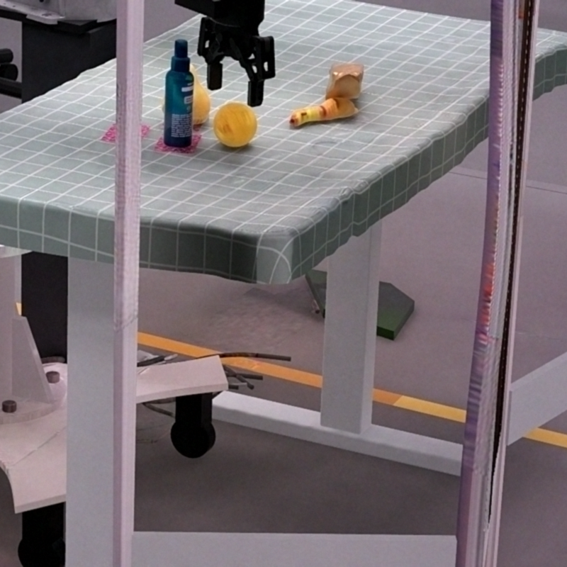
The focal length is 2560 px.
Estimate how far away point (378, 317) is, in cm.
506.3
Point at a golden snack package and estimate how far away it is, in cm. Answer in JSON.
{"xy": [346, 87], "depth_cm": 377.4}
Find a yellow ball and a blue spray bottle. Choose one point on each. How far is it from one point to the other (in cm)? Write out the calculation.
Yellow ball: at (229, 130), depth ≈ 361.2 cm
Blue spray bottle: at (176, 103), depth ≈ 360.6 cm
Offset across the image ≈ 8.4 cm
Depth offset = 361.2 - 360.6 = 0.6 cm
Distance = sqrt(offset across the image^2 + depth offset^2) = sqrt(8.4^2 + 0.6^2) = 8.4 cm
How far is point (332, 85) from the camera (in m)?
3.777
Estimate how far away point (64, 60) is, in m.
4.242
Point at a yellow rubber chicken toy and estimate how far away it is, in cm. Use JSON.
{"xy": [333, 108], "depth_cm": 376.9}
